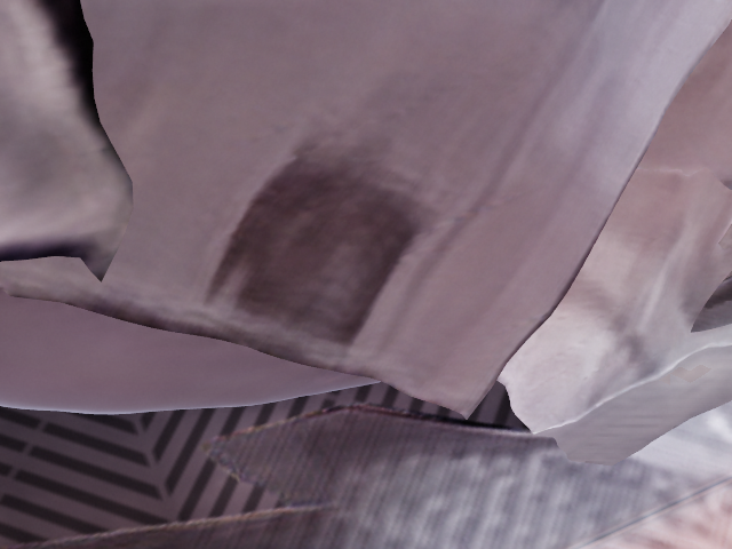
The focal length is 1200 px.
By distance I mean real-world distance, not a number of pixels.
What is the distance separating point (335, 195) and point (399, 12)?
0.206 feet

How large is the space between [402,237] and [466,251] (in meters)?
0.028

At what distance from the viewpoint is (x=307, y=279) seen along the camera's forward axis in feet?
1.207

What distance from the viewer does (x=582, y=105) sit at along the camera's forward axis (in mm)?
361

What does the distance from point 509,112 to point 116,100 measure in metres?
0.112

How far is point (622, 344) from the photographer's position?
0.537 meters

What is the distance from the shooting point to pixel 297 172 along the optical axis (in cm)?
33.5

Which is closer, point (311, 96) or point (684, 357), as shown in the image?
point (311, 96)

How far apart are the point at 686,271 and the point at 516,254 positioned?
0.166 meters

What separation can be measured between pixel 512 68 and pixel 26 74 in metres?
0.143

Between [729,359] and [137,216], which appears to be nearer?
[137,216]

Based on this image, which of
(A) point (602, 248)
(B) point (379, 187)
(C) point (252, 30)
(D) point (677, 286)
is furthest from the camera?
(D) point (677, 286)

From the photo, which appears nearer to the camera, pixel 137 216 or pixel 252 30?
pixel 252 30

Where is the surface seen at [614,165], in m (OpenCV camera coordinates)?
(0.080, -0.035, 0.388)

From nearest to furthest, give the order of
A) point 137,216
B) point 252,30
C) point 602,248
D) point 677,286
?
point 252,30 < point 137,216 < point 602,248 < point 677,286

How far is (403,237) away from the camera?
1.211ft

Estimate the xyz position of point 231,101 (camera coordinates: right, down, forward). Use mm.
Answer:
(-34, -44, 307)

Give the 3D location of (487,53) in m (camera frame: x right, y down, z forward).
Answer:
(0.033, -0.059, 0.322)

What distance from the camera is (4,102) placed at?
237 millimetres

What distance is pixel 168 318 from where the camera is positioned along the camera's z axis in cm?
35.9

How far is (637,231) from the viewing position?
499 millimetres

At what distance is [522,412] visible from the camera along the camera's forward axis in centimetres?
53.5

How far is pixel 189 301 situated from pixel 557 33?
0.132 m
